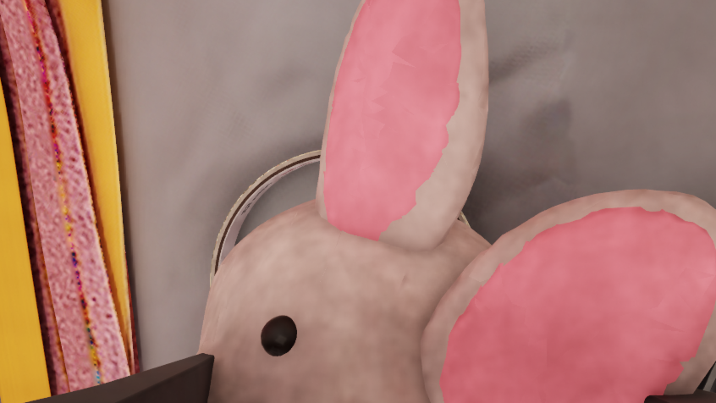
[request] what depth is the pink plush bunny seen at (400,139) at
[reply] Around 9.2 centimetres.
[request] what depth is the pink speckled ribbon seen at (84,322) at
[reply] Around 21.3 centimetres.
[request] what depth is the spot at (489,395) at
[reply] Around 7.8 centimetres.
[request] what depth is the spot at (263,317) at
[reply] Around 9.7 centimetres.
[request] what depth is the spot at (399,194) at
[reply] Around 9.4 centimetres.
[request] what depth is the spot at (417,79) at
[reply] Around 9.0 centimetres.
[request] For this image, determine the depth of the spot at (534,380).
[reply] Around 7.4 centimetres.
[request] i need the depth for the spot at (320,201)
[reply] Around 10.3 centimetres.
